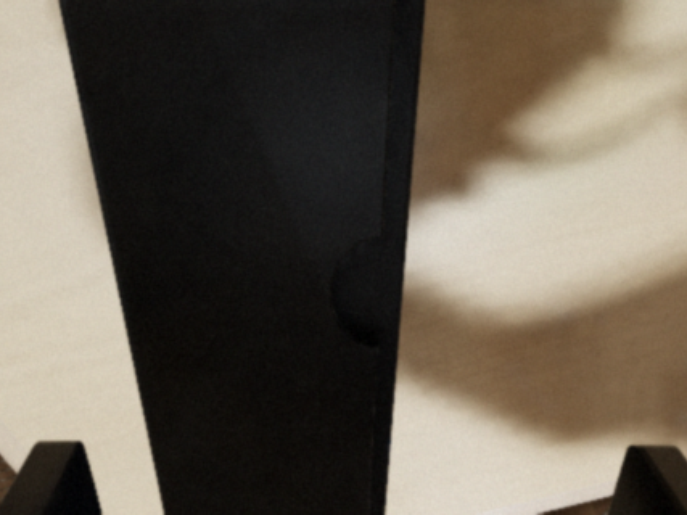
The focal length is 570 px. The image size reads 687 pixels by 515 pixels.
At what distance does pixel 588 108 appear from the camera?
0.237m

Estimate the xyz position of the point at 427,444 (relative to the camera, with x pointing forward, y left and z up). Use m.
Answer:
(0.323, -0.047, -0.106)

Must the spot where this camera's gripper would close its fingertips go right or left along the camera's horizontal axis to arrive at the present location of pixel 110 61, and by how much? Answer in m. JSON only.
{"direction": "left", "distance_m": 0.034}

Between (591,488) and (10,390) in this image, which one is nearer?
(10,390)

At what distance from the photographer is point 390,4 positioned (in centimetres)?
7.9

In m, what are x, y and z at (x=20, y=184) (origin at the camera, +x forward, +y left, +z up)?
(0.236, 0.138, 0.031)

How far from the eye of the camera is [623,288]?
28.0cm

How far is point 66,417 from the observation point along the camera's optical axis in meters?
0.298

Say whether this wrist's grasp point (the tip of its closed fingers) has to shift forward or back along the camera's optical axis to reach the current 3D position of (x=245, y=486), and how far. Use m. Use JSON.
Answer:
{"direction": "forward", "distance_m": 0.018}

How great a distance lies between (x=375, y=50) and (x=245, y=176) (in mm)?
27

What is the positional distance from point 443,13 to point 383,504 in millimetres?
174

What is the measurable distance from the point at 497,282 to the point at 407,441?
0.359 feet

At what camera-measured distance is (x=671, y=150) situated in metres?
0.248

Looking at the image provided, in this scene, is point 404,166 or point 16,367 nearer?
point 404,166

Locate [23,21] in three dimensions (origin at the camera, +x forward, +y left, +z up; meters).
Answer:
(0.207, 0.119, 0.088)

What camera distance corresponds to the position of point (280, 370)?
0.109 m

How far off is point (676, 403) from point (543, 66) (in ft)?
0.680

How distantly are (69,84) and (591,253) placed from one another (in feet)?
0.781

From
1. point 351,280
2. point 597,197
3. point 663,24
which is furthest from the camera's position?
point 597,197

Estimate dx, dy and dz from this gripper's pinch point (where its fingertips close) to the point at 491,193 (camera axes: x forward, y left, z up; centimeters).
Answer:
(14.7, -6.4, 6.0)

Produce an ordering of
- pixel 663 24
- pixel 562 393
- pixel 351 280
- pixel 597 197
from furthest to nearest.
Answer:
pixel 562 393 > pixel 597 197 > pixel 663 24 > pixel 351 280

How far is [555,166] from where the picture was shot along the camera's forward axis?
24.8cm

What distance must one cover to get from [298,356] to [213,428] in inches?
1.01

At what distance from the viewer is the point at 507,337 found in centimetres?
29.0

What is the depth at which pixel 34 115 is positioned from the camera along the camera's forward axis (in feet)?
0.733

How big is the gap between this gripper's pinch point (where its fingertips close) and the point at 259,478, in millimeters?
30
